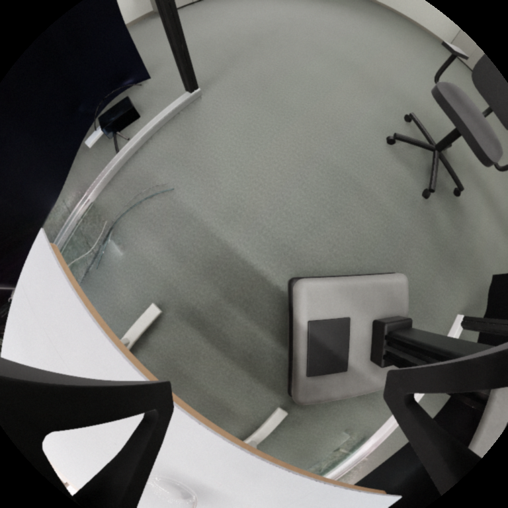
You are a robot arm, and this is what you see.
> In a straight line, how far is pixel [298, 481] from the fingertips?
(A) 0.468m (B) 0.255m (C) 0.139m (D) 0.857m
B
> What translation of the gripper, in its own frame, lands the fingertips on pixel [260, 462]?
(A) left: 0.004m, up: 0.170m, forward: 0.117m (B) left: 0.004m, down: 0.170m, forward: 0.117m
B
> how far sideways is pixel [40, 308] from the tool tip
(A) left: 0.320m (B) right: 0.320m
A
> How far ahead of your fingertips is pixel [40, 308], counting only the way the gripper faces?
(A) 0.119m (B) 0.047m (C) 0.029m (D) 0.075m
A
